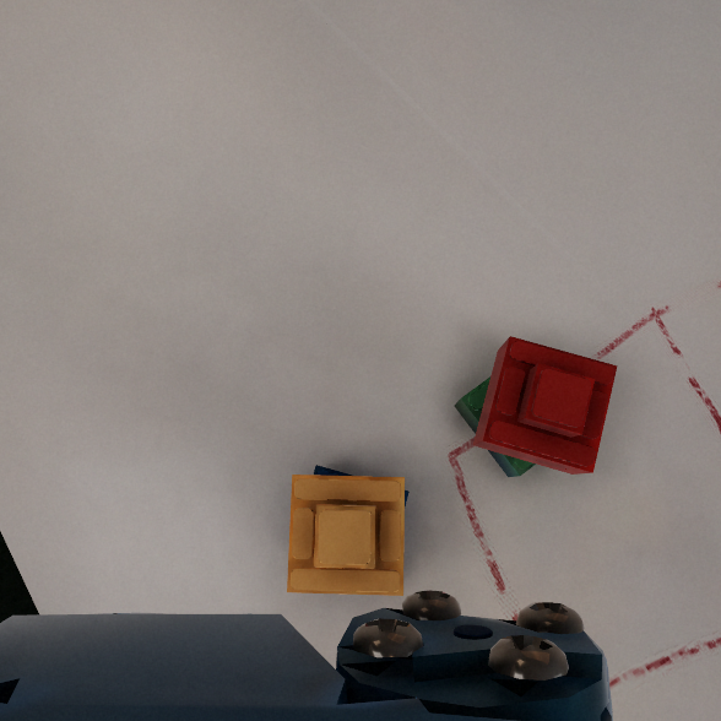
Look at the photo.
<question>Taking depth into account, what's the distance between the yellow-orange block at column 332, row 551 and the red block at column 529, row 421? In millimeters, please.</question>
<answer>about 64 mm</answer>
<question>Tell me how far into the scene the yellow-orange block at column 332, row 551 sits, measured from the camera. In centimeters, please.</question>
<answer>about 16.5 cm</answer>
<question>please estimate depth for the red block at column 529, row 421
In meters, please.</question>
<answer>about 0.175 m</answer>
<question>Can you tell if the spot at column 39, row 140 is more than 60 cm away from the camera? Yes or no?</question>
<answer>no</answer>
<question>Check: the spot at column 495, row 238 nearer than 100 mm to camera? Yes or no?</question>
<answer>no</answer>
